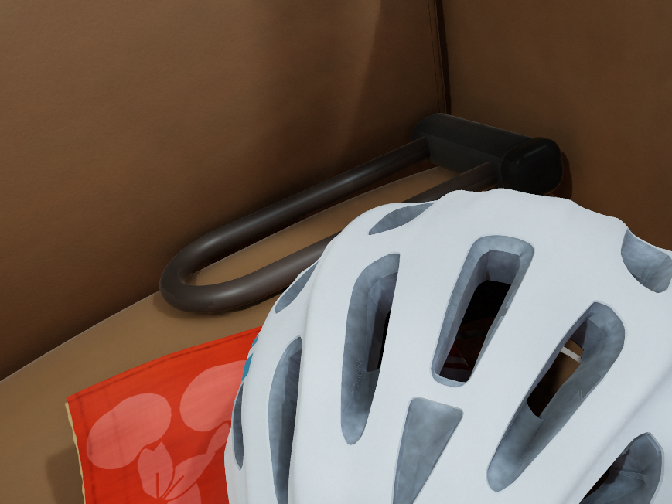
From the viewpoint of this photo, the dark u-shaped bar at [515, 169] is 51.4 cm away.
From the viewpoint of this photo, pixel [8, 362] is 59.0 cm away.
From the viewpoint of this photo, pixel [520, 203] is 31.7 cm away.
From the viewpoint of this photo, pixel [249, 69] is 53.2 cm away.
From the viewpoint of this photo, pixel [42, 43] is 46.9 cm away.
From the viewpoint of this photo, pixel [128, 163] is 52.2 cm away.
